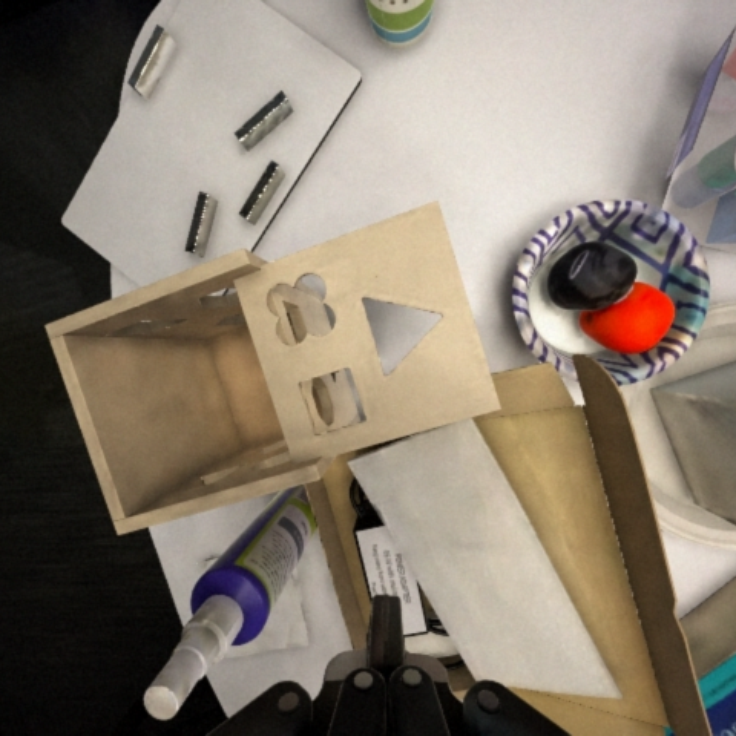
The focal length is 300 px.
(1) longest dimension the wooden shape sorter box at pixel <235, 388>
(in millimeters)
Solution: 252 millimeters
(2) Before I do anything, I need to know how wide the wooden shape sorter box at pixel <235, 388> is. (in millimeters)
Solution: 140 millimeters
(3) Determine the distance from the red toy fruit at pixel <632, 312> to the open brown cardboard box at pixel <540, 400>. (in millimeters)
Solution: 106 millimeters
